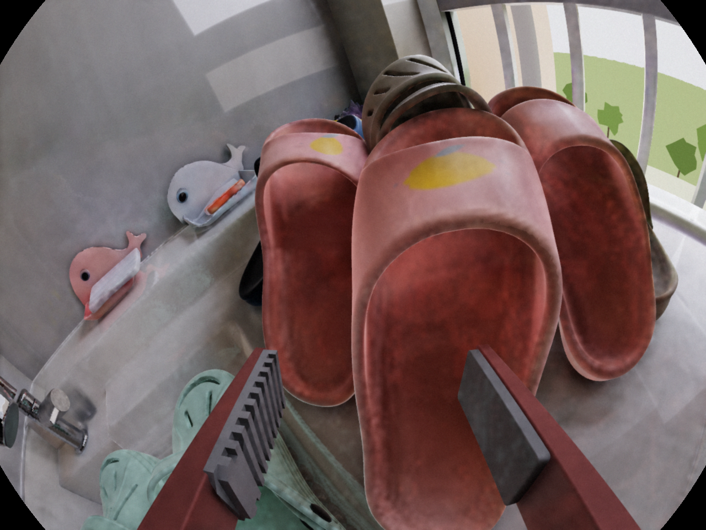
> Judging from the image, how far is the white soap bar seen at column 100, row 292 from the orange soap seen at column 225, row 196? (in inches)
~9.7 in
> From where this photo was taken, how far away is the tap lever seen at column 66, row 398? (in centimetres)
~19.7 cm
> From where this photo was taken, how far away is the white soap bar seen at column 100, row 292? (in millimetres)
~291 mm
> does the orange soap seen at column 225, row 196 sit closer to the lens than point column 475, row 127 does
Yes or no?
no
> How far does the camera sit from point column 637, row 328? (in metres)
~0.110 m
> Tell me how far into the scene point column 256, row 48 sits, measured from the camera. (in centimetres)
~35.3 cm
